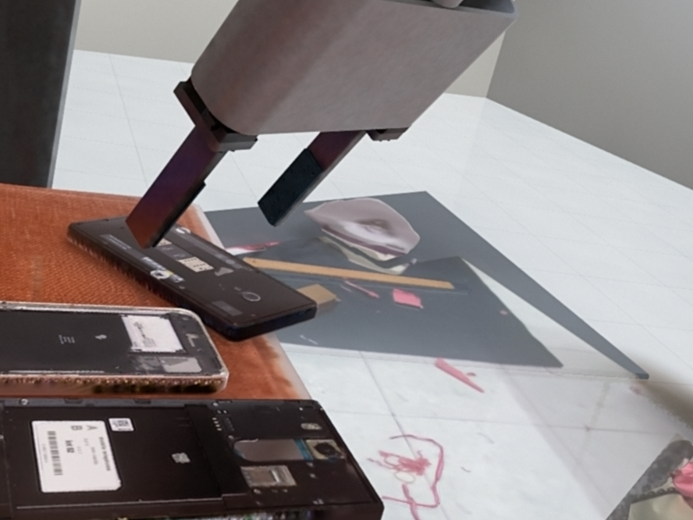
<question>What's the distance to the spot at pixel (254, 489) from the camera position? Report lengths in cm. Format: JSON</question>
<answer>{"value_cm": 34.8}</answer>
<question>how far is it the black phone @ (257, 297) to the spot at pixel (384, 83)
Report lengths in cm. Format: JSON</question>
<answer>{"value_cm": 14.7}</answer>
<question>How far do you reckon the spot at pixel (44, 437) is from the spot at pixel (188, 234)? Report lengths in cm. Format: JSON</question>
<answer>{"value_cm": 25.8}</answer>
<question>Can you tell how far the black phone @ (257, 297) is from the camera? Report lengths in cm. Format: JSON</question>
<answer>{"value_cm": 53.0}</answer>
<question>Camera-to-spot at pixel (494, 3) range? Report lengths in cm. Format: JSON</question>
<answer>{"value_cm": 47.2}</answer>
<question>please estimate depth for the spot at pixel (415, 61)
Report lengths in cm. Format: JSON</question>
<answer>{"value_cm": 45.4}</answer>
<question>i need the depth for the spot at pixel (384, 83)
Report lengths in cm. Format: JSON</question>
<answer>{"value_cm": 45.5}</answer>
